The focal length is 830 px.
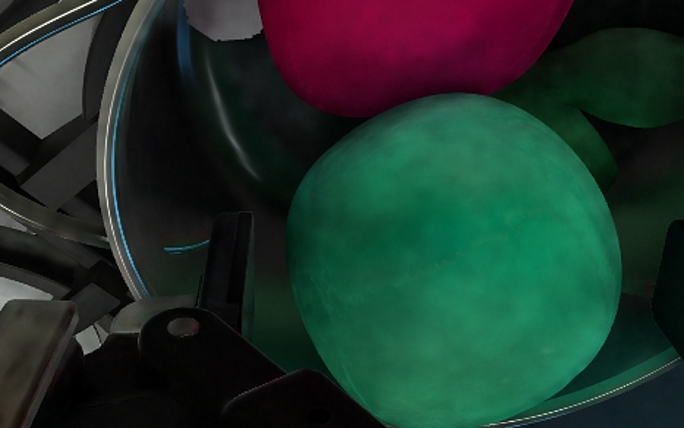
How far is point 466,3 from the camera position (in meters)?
0.14

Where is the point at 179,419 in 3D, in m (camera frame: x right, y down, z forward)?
(-0.022, 0.027, 0.111)

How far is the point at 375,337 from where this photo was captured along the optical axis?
0.14m

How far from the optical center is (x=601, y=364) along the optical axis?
180 mm

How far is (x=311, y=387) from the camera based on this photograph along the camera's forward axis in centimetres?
9.3

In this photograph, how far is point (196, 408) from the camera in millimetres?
100

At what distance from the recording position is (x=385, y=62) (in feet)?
0.47

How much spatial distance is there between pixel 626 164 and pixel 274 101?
0.09 meters

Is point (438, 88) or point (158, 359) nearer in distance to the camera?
point (158, 359)

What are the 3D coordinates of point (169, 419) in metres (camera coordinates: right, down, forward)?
(-0.023, 0.027, 0.110)

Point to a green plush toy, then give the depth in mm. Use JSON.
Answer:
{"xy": [444, 261], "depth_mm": 133}

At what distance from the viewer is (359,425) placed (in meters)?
0.09

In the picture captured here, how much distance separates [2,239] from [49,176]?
3.7cm

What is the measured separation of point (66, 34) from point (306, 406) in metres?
0.14

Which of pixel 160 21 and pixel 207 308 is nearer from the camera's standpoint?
pixel 207 308

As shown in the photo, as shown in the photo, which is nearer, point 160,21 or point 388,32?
point 388,32

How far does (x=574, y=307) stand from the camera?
141mm

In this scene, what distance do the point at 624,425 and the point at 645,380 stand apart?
0.04 metres
